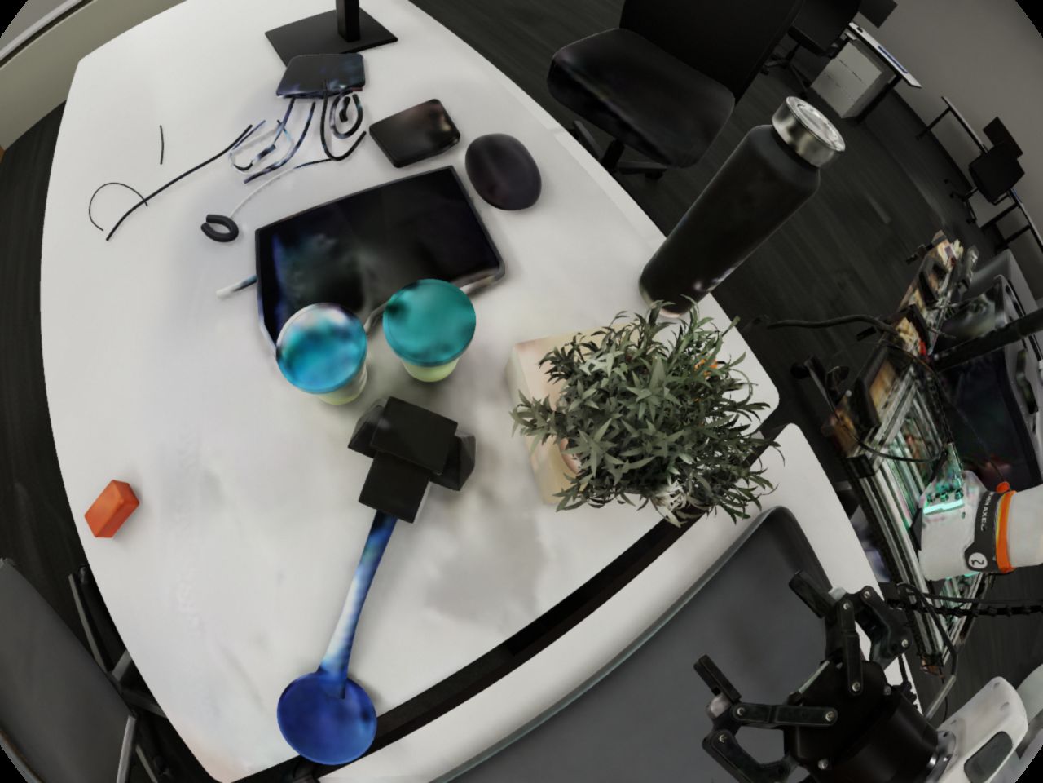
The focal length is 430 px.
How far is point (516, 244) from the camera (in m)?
0.450
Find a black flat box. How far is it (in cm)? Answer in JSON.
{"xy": [396, 138], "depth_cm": 45.0}
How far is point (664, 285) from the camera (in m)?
0.415
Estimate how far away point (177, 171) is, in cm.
40.2
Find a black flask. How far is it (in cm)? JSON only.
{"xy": [705, 239], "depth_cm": 33.9}
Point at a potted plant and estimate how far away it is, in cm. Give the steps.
Position in the image: (618, 438)
Edge pixels: (608, 327), (677, 525)
Span in pixels = sqrt((677 - 608)^2 + (525 - 327)^2) = 210 px
True span ≈ 11.3 cm
Depth = focal length * true span / span in pixels = 430 * 11.3 / 210 = 23.1 cm
